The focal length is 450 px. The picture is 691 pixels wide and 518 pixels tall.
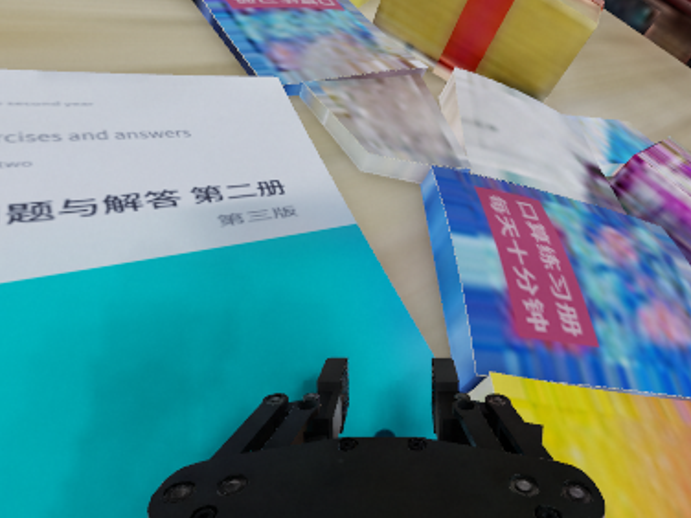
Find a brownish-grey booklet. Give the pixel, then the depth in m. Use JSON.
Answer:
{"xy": [373, 114], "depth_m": 0.337}

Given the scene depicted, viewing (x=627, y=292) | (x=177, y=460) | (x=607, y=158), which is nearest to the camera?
(x=177, y=460)

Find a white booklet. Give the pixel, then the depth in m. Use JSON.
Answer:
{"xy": [537, 158], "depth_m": 0.357}

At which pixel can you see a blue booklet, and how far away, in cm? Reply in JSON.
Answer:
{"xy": [521, 315], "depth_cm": 23.9}

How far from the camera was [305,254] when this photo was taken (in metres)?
0.23

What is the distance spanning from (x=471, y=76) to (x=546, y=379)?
0.962 feet

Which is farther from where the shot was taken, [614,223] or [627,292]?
[614,223]

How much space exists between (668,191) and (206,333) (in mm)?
377

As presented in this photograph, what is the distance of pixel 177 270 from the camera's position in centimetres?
20.6

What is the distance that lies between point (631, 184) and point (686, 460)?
9.57 inches

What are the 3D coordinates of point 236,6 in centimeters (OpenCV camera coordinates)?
(-8.9, -21.4, 37.9)

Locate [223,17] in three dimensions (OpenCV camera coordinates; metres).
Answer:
(-0.096, -0.197, 0.367)

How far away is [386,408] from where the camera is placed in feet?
0.63

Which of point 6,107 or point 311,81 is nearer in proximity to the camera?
point 6,107

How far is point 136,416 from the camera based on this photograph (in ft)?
0.55

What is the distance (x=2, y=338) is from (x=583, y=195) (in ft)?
1.20

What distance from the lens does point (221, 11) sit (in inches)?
14.56

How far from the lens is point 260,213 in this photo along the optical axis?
0.24 m

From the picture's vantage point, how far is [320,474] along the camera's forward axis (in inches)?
4.01

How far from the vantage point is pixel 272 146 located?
0.889 ft
